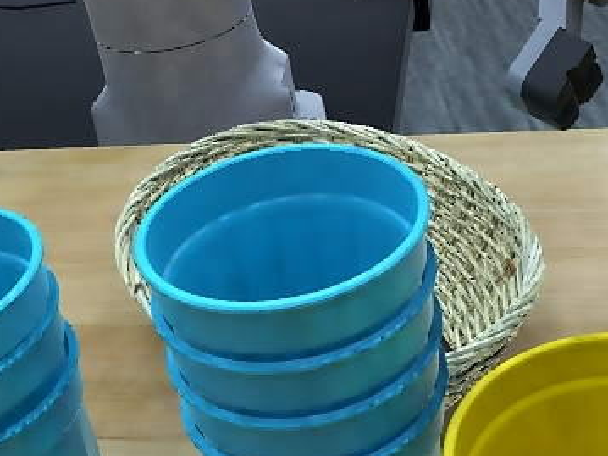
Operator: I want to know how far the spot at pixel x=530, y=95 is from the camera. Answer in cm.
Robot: around 25.8 cm
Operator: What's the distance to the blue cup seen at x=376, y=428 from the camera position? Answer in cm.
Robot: around 27.6 cm
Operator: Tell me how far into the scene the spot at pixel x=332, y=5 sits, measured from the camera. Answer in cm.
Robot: around 111.2 cm
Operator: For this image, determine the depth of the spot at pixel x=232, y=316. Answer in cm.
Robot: around 25.3 cm
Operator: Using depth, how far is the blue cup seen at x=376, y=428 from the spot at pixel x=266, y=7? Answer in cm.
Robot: around 90.1 cm
